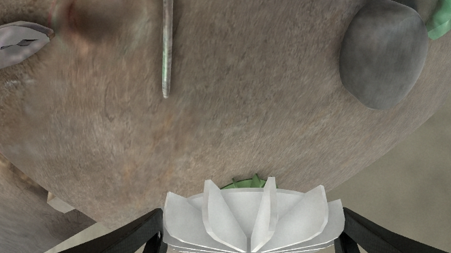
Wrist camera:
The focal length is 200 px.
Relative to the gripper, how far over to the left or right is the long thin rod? 44 mm to the left
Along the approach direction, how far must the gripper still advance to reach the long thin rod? 36 mm
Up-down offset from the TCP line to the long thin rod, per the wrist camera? 96 mm up
